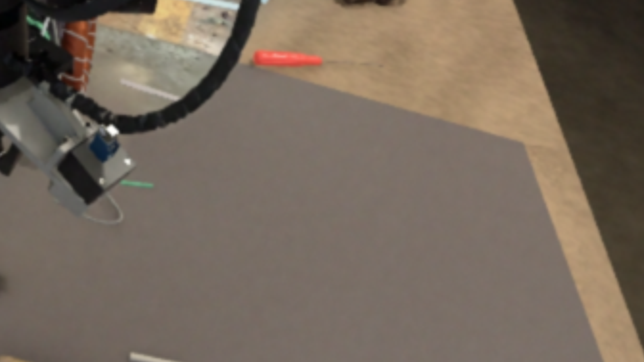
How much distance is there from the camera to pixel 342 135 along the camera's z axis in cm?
72.5

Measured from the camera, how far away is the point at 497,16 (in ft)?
3.308

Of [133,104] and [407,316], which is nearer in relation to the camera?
[407,316]

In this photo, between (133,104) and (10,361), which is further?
(133,104)

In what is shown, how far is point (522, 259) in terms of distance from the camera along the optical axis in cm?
66.6

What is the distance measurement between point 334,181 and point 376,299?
0.128 m

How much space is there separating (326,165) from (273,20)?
9.31 inches

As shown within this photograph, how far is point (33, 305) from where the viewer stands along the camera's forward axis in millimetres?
488

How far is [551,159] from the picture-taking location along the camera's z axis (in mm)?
794

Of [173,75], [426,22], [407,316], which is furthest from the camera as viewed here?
[426,22]

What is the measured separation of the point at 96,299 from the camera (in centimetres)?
50.6

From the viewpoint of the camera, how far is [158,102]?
0.684 m

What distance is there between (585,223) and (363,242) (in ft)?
0.739

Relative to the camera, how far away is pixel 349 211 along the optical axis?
64.8cm

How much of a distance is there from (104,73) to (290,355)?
0.323 meters

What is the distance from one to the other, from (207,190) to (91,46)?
0.548 feet

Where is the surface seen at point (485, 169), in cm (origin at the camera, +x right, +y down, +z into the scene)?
(14.9, -1.0, 74.9)

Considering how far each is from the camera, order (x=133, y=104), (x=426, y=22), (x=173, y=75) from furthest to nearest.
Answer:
(x=426, y=22), (x=173, y=75), (x=133, y=104)

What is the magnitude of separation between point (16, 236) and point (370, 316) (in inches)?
10.06

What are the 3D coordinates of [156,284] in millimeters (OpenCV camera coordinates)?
(-113, 71, 531)

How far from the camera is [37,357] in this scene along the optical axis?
0.461 m

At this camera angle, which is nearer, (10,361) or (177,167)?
(10,361)

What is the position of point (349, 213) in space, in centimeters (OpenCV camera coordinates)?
(2.2, 2.6, 64.7)
